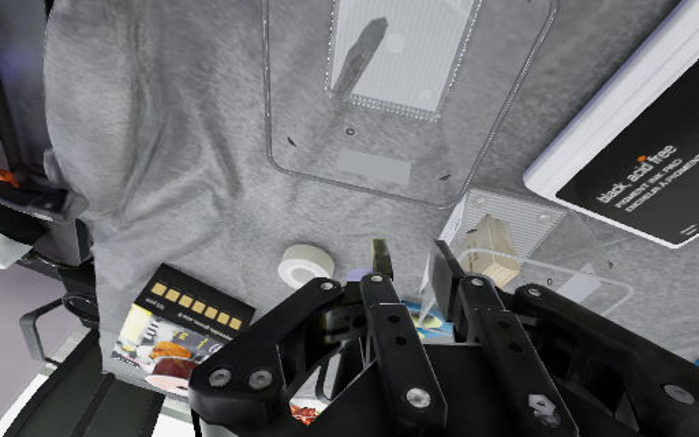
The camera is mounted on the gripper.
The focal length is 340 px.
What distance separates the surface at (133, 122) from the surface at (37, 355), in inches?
It's about 57.2 inches.
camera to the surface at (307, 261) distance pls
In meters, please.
Around 0.322 meters.
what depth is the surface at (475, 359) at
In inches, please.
It's roughly 3.6 inches from the lens.
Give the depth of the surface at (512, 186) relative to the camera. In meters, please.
The surface at (512, 186) sits about 0.248 meters away.
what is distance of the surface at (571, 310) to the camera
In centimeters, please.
I'd estimate 10.9 centimeters.
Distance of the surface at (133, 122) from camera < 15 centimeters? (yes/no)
No
